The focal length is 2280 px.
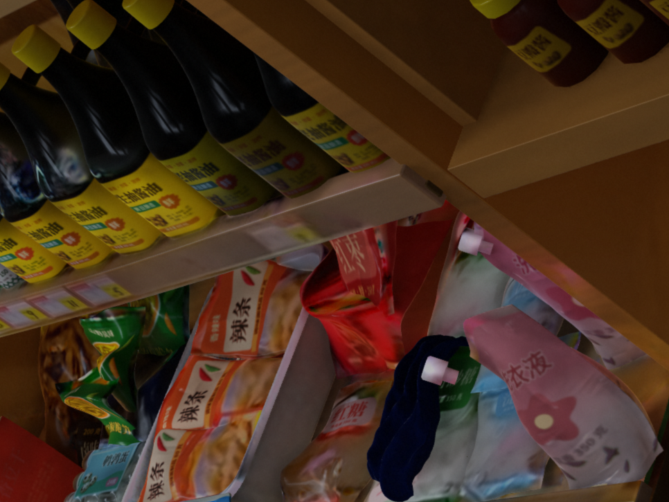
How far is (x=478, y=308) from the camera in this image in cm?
224.2

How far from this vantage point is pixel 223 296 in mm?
2496

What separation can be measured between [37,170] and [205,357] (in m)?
0.443

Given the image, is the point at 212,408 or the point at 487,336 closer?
the point at 487,336

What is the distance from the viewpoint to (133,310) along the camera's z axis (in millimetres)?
2584

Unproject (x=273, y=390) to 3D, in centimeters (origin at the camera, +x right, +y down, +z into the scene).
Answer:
(-6.2, 14.2, 232.8)

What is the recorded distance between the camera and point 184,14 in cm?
186.0

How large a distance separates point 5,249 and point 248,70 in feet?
1.496

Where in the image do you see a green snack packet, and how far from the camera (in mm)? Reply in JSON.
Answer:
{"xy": [113, 333], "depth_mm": 2599}

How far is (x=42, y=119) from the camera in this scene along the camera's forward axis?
81.22 inches

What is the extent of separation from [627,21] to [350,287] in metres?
0.771

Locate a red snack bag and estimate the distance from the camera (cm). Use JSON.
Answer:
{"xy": [384, 346], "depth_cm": 229.5}

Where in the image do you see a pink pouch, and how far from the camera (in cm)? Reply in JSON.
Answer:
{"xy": [583, 419], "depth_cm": 190.5}

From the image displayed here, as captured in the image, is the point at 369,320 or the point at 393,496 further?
the point at 369,320

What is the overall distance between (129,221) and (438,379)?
0.359m

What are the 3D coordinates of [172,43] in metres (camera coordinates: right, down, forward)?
(-0.133, -0.169, 1.863)

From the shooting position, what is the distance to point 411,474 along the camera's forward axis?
2132mm

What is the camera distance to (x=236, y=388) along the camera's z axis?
2.399m

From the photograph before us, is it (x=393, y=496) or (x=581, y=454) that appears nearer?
(x=581, y=454)

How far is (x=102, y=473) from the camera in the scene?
2.556 m
